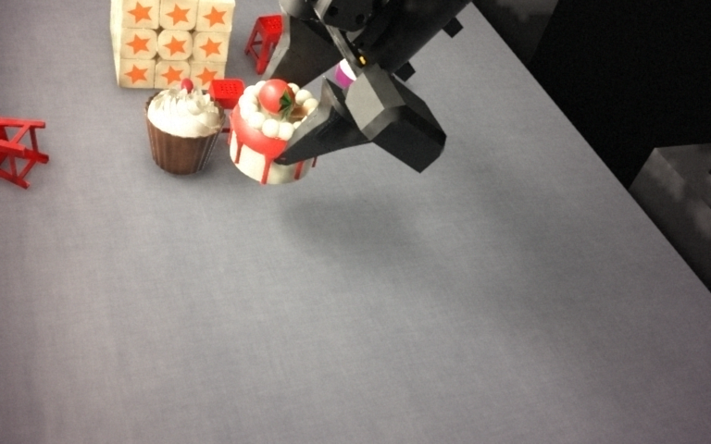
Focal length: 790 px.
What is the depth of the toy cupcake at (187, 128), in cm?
59.5
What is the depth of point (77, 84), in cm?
64.5
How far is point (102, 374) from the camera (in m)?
0.46
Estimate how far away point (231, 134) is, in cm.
54.5
